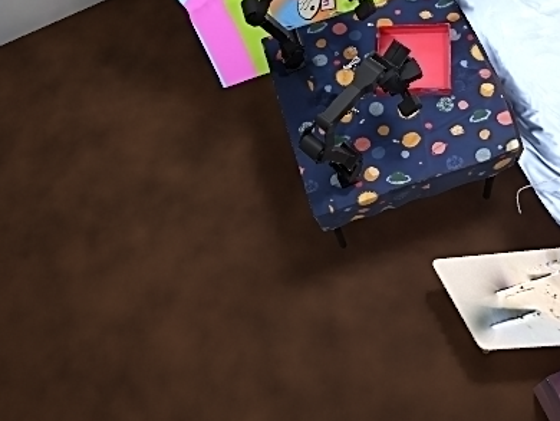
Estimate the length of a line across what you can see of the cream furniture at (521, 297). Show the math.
True size ≈ 29.5 cm
Edge pixels: (517, 251), (526, 347)
Apparent size = √((526 − 517)² + (347 − 251)²) = 96 px
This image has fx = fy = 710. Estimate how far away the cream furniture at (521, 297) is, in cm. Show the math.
Distance = focal length × true size / apparent size = 710 × 29.5 / 96 = 218.2 cm
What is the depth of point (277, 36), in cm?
222.3
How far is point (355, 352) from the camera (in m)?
2.47
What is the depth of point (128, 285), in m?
2.74
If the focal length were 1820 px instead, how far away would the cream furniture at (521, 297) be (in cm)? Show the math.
Distance = focal length × true size / apparent size = 1820 × 29.5 / 96 = 559.3 cm
